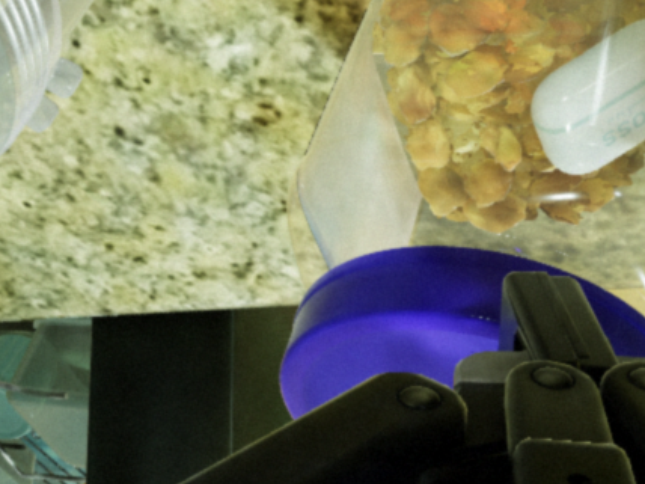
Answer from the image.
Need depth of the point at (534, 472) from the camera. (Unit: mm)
Around 99 millimeters
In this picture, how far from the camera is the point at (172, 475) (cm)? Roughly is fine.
Around 65 centimeters
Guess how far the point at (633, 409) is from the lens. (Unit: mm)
Around 119 millimeters
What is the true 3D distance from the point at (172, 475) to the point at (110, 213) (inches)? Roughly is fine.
Around 8 inches
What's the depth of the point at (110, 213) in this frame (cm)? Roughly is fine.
Around 55 centimeters
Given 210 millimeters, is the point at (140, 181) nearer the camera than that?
No
